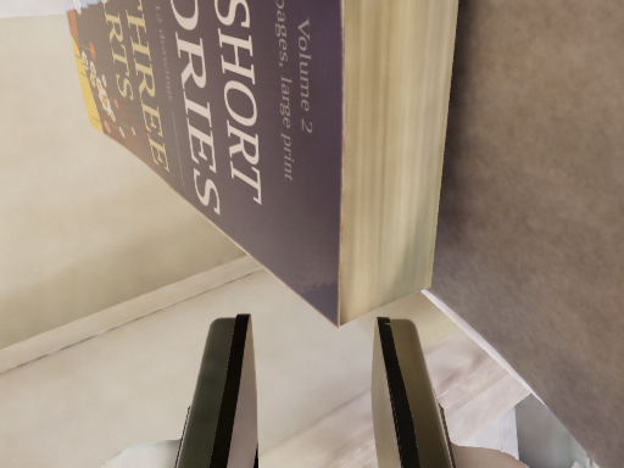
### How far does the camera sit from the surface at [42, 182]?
roughly 516 millimeters

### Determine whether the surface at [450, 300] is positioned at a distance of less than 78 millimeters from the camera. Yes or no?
no

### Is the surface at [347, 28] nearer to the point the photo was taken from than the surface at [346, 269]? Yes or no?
yes

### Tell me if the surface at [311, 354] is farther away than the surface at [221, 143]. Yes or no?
yes

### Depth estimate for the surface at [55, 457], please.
roughly 309 millimeters

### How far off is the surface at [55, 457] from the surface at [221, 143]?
roughly 244 millimeters

